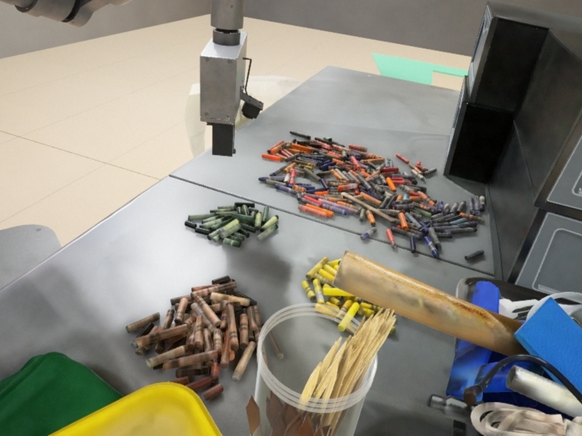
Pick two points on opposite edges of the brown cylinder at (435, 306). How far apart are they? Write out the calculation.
Actual size ≈ 3.4 cm
Opposite edges: (427, 326), (442, 291)
Apparent size = √((442 − 427)² + (326 − 291)²) = 38 px
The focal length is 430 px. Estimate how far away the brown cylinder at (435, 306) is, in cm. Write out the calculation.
Depth = focal length × actual size ÷ apparent size = 430 × 3.4 ÷ 38 = 38.5 cm
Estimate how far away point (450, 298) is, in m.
0.394
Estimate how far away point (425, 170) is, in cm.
84.6
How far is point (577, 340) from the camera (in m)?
0.367
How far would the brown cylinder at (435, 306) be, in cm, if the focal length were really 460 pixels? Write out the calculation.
Depth = focal length × actual size ÷ apparent size = 460 × 3.4 ÷ 38 = 41.2 cm
